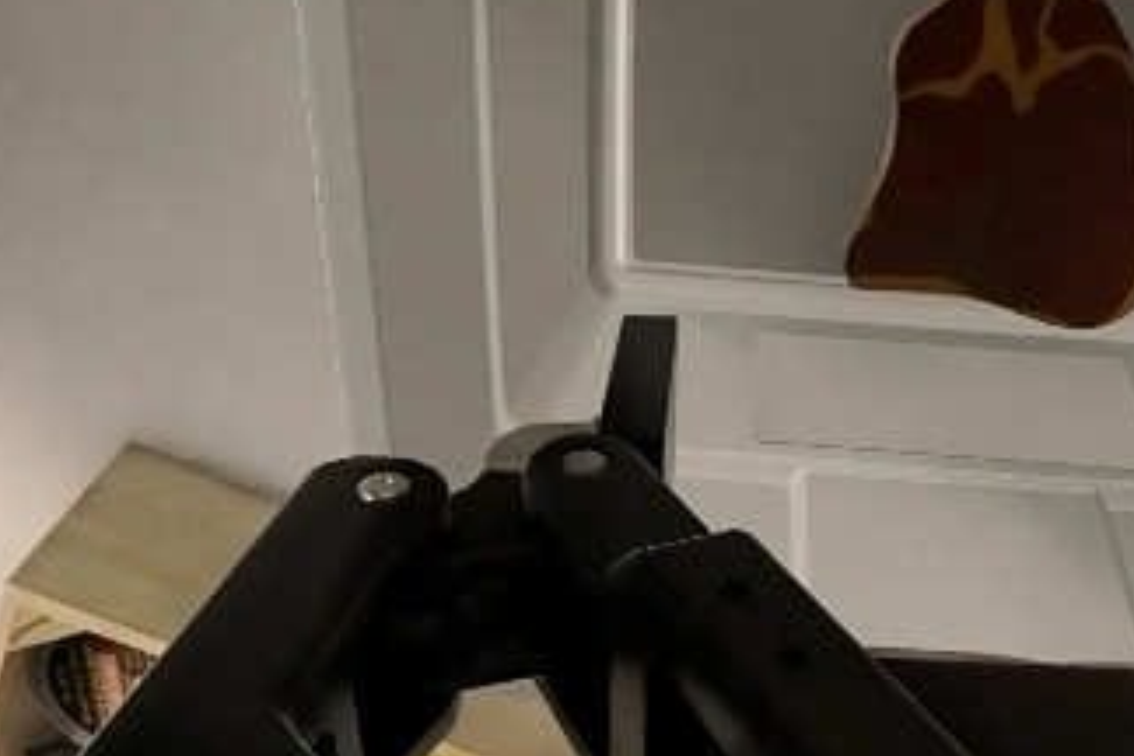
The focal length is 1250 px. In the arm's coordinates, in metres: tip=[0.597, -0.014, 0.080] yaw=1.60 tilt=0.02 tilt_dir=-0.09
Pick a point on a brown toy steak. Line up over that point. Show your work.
Brown toy steak: pixel (1051, 180)
Where the gripper would land: (856, 142)
Offset right in the picture ≈ 0.040 m
Offset up in the picture ≈ -0.003 m
Picture right, in the arm's axes = (cos(yaw), sin(yaw)) = (cos(1.60), sin(1.60)) = (-0.029, 1.000)
Picture up, in the arm's axes = (-sin(yaw), cos(yaw)) = (-1.000, -0.029)
Move = offset right × picture right + offset up × picture up = 0.040 × (-0.029, 1.000) + (-0.003) × (-1.000, -0.029) = (0.002, 0.040) m
Goal = tip + move = (0.597, -0.014) + (0.002, 0.040) = (0.599, 0.026) m
Distance to move = √(0.002² + 0.040²) = 0.040 m
Lined up before moving (within 0.02 m)? 0.040 ≥ 0.02, so no
